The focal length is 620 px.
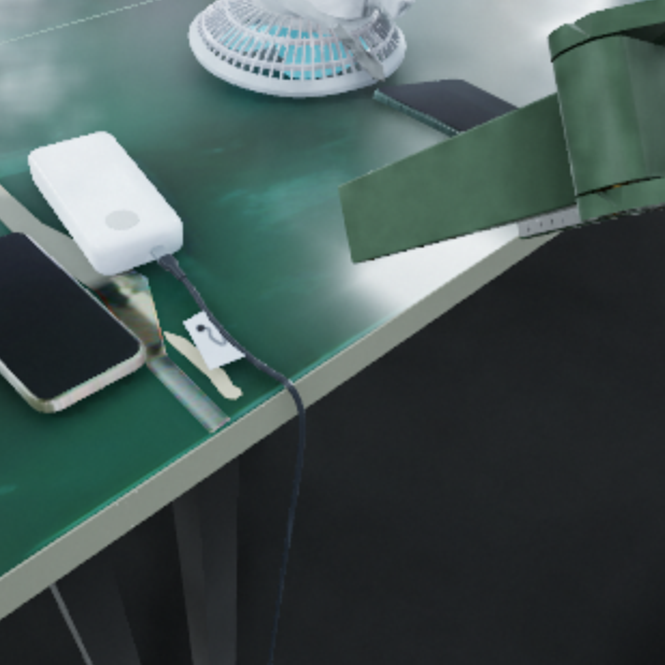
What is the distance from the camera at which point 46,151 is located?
452 mm

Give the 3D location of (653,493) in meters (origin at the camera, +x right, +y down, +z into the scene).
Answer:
(0.543, 0.291, 1.261)

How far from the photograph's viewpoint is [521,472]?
4.116ft

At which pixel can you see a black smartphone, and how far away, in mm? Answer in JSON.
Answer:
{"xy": [76, 360], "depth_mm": 322}

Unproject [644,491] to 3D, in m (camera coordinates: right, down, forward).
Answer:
(0.530, 0.288, 1.262)

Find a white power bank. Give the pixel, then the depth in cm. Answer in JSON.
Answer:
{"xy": [108, 224], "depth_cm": 39.2}

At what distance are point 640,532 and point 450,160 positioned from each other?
1201 mm

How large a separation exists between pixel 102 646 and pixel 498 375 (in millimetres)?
1096

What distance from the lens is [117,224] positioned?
393 mm

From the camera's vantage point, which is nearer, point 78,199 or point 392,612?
point 78,199

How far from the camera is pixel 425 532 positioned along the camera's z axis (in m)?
1.131

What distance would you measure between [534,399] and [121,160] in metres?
1.124

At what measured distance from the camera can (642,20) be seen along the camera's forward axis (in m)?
0.117

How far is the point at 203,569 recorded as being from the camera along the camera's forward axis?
54.3 centimetres

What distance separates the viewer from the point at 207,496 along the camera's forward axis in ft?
1.545

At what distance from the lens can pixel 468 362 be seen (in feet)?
4.757

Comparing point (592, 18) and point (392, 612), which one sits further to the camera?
point (392, 612)

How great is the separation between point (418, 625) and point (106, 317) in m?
0.848
